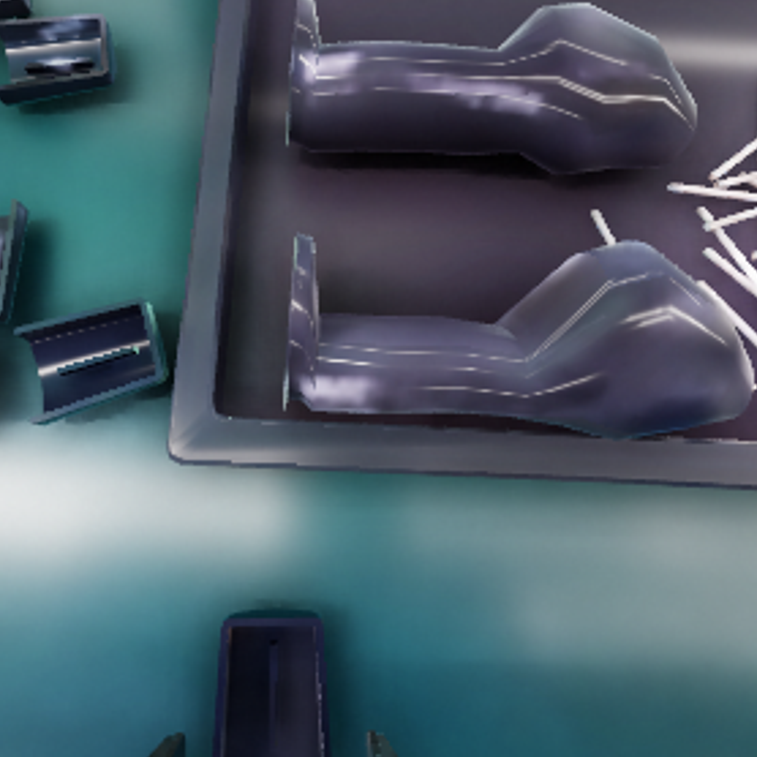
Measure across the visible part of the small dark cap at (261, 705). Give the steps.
Physical span: about 2.0 cm
Endpoints: (215, 705), (326, 705)
Span in the image = 326 - 215 = 111 px
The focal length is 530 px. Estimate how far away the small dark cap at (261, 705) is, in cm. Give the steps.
Distance from the camera = focal length * physical span / span in the image = 530 * 2.0 / 111 = 9.5 cm
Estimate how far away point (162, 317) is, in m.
0.123
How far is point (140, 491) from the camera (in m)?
0.112
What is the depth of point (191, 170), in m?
0.133
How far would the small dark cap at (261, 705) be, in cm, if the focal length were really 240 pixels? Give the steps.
Distance from the camera = focal length * physical span / span in the image = 240 * 2.0 / 111 = 4.3 cm
